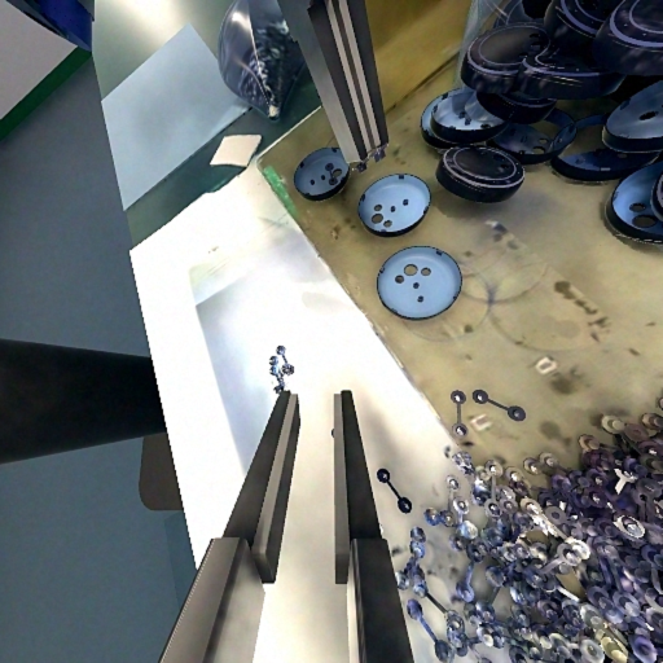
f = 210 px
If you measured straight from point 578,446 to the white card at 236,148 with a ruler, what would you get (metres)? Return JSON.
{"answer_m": 0.491}
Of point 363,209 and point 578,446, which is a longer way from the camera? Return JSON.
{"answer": "point 363,209"}
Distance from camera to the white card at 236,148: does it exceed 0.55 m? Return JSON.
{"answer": false}
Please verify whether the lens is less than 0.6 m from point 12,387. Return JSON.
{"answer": true}
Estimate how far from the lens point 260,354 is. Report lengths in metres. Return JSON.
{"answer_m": 0.222}
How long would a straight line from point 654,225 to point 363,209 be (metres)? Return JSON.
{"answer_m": 0.209}
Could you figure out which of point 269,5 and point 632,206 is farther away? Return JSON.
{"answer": "point 269,5"}
